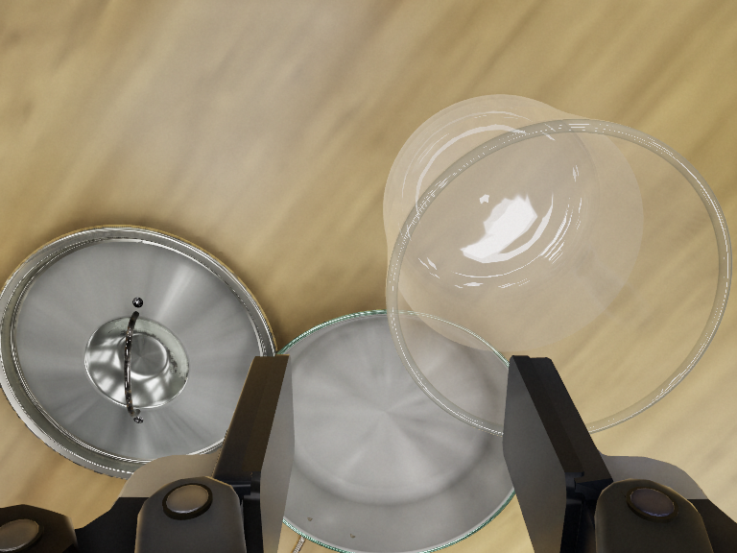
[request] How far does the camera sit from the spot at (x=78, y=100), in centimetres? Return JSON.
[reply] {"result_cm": 24.0}
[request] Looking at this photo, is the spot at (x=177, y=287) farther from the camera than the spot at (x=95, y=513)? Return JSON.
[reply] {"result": false}
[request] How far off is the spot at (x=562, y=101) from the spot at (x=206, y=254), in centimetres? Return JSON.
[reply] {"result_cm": 15.0}
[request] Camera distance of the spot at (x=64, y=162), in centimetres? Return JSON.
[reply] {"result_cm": 24.8}
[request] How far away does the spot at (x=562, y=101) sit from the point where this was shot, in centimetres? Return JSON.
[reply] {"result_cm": 24.1}
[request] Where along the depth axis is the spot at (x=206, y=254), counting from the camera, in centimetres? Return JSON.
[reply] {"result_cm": 25.3}
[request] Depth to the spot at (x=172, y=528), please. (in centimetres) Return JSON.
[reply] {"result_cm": 7.3}
